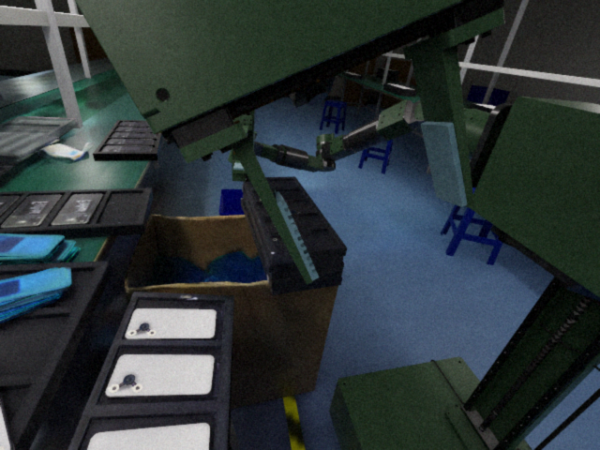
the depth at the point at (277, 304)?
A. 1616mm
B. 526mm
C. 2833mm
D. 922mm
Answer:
D
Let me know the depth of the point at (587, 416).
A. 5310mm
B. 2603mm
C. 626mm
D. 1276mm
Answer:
D
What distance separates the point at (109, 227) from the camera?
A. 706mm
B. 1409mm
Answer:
A
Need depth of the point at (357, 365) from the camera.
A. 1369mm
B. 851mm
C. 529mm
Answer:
A
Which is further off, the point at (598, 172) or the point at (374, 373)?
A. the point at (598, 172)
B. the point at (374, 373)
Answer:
B
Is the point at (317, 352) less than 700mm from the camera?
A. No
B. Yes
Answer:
A
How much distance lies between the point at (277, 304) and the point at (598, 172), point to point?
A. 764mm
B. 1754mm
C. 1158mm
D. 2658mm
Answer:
A
